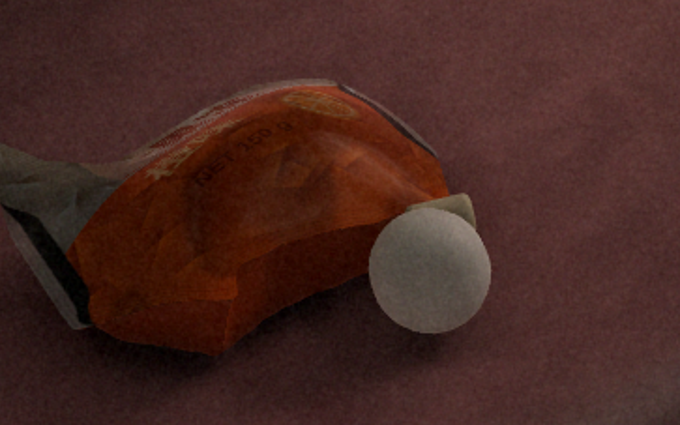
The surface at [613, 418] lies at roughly 18.6 in from the camera.
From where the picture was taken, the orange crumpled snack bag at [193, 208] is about 19.9 in away.
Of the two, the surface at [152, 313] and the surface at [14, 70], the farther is the surface at [14, 70].
